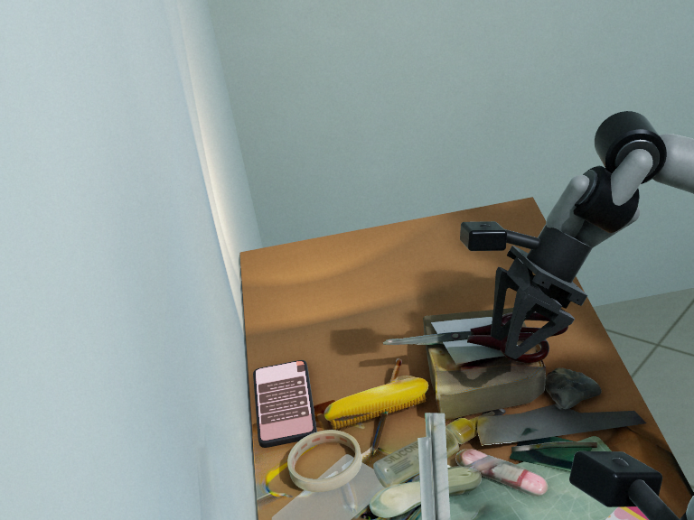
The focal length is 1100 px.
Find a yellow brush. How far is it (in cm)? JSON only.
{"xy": [413, 391], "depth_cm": 129.8}
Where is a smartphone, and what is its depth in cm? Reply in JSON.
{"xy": [280, 385], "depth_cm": 137.5}
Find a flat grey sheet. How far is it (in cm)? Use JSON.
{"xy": [553, 418], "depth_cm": 126.1}
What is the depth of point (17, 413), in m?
0.419
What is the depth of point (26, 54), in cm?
54.5
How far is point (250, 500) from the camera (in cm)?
118.6
